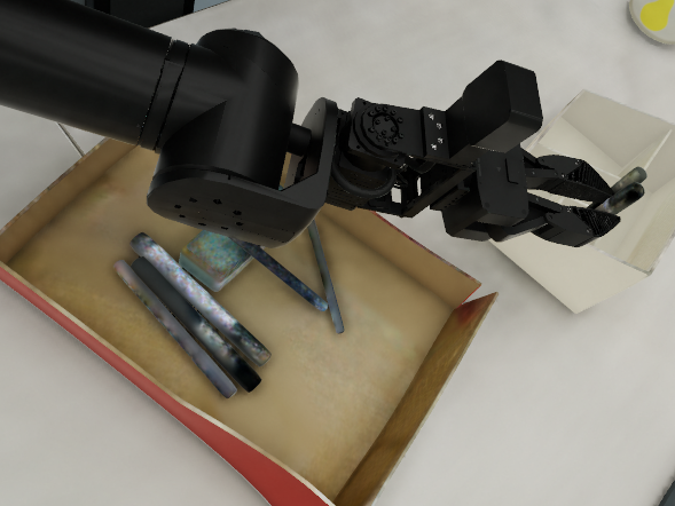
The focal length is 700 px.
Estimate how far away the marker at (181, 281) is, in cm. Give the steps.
Real size ≈ 15.2 cm
Endpoints: (134, 237), (267, 361)
Apparent size = √((267 - 134)² + (361 - 237)²) = 182 px
Distance = focal length × real size / apparent size = 700 × 15.2 / 182 = 58.5 cm
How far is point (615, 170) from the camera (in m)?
0.863
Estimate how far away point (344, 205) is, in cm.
53.1
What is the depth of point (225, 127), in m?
0.427
